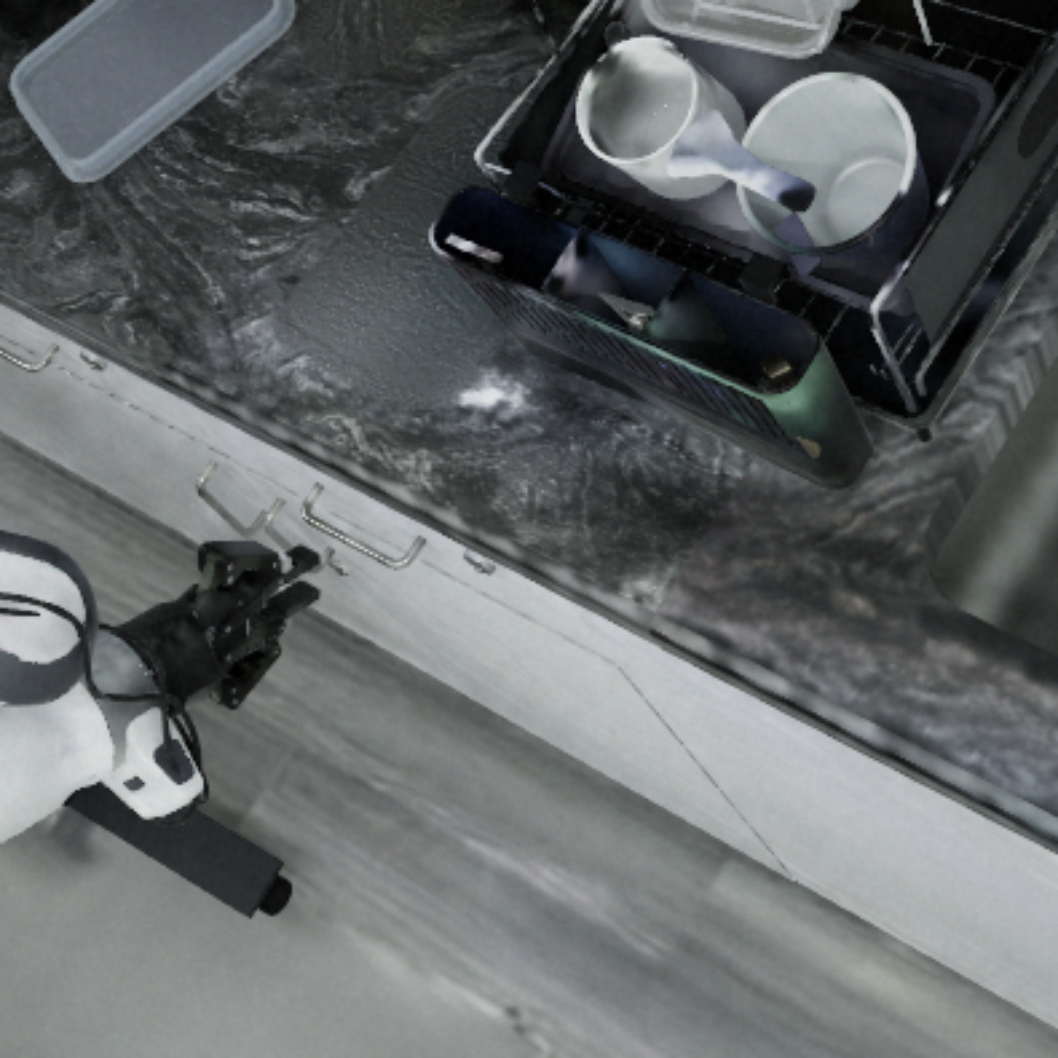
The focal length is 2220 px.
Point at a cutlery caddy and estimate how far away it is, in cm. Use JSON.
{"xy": [700, 384], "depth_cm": 127.6}
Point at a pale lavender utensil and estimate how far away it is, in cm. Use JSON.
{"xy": [711, 154], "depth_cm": 128.3}
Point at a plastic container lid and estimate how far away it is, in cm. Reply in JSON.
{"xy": [92, 70], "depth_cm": 175.8}
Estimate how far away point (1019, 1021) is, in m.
2.034
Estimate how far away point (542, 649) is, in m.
1.725
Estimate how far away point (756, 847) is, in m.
2.006
